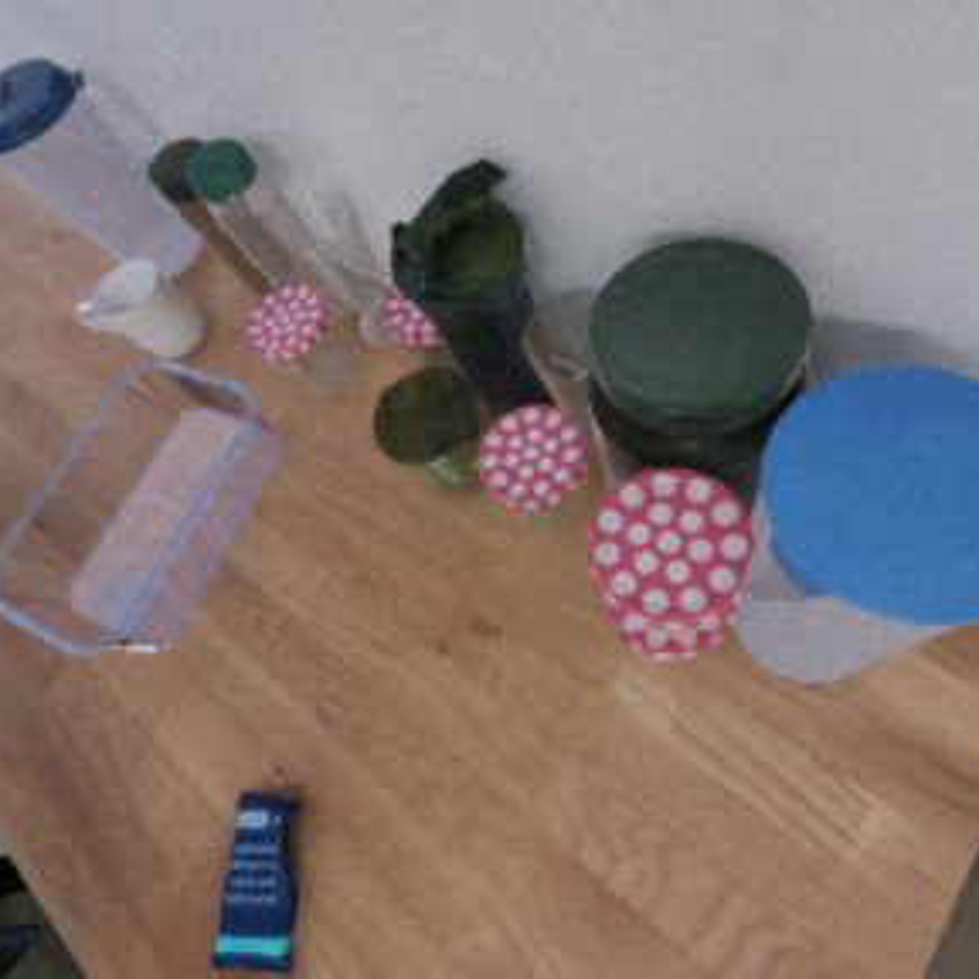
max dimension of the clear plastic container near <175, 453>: 10.9 inches
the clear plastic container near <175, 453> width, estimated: 7.7 inches
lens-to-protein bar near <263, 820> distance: 18.3 inches
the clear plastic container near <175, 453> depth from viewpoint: 26.0 inches
